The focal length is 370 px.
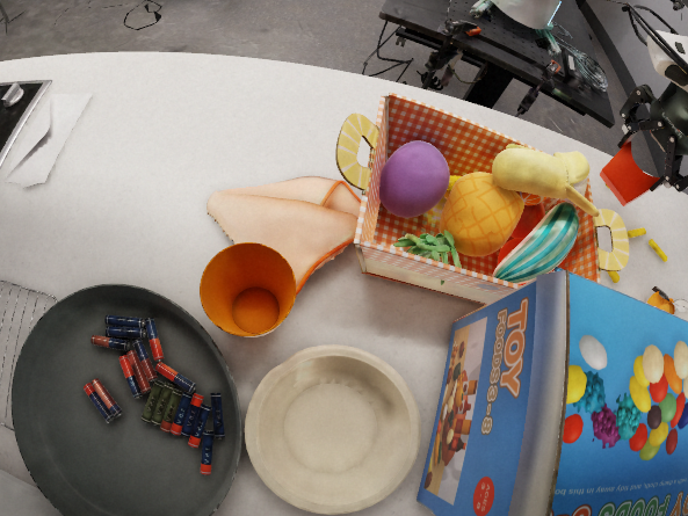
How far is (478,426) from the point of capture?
0.860 feet

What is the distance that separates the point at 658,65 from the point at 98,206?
2.092 ft

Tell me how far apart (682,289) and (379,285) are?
589mm

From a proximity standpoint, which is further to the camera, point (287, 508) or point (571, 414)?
point (287, 508)

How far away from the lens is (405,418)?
31.7 cm

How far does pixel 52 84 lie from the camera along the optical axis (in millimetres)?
432

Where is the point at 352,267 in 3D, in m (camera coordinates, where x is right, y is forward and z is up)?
(0.009, 0.398, -0.010)

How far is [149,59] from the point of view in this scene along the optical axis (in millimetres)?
469

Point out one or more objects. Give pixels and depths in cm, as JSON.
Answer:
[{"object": "white flat strip", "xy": [55, 125], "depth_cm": 40.3}, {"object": "cream bowl", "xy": [316, 452], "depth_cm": 32.2}, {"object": "battery", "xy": [169, 412], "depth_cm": 30.2}, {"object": "toy pineapple", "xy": [473, 225], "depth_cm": 34.2}, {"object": "blue toy food box", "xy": [524, 430], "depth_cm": 20.0}, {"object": "yellow peeled banana toy", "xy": [516, 174], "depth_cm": 31.8}]

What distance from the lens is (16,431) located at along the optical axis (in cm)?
24.1

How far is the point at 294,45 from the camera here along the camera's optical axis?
1736mm

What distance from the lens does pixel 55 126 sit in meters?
0.402

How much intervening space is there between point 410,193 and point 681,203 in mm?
701

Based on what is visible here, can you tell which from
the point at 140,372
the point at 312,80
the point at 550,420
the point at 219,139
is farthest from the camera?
the point at 312,80

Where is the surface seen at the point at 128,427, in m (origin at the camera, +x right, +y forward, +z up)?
(-0.213, 0.298, -0.165)

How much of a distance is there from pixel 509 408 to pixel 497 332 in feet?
0.240

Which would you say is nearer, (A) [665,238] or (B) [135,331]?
(B) [135,331]

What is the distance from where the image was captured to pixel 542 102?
6.261 ft
